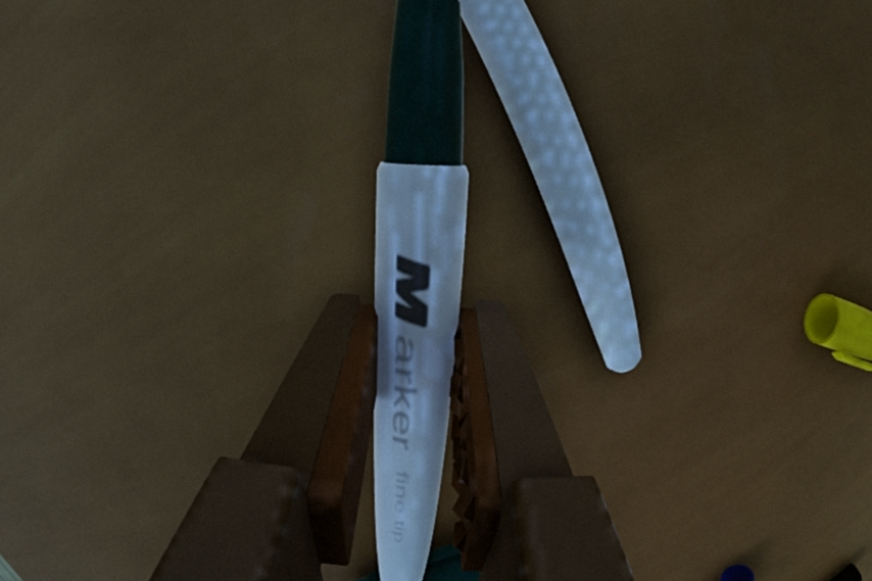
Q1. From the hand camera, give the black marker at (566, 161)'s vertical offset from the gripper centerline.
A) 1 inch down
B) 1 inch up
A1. B

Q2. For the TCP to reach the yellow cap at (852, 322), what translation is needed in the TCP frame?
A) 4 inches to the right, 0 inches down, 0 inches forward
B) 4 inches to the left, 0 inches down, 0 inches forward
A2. A

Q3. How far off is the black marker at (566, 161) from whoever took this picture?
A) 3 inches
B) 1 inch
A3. A

